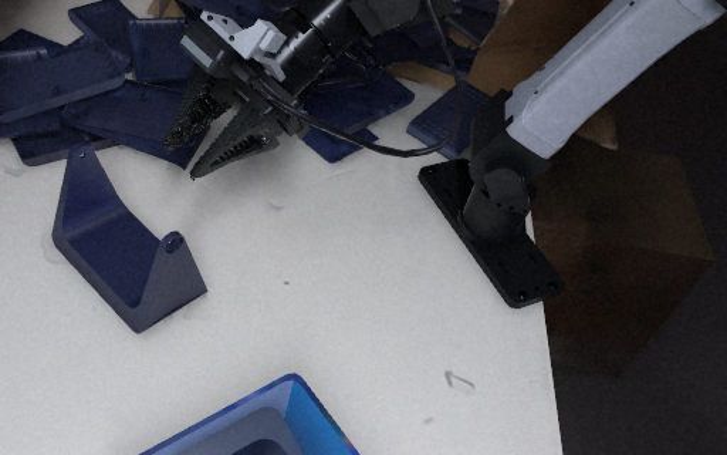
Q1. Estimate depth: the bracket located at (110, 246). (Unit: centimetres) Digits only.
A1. 68.5

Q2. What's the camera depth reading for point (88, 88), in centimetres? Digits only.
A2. 79.1

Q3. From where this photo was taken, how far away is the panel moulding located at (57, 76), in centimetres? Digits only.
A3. 80.8

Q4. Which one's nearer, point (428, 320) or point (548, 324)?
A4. point (428, 320)

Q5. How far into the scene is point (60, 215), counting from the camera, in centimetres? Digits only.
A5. 67.5

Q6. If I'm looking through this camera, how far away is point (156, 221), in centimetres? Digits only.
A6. 74.0

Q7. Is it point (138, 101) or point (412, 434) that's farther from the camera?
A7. point (138, 101)

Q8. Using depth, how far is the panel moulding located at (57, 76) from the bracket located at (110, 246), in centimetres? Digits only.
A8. 23.9

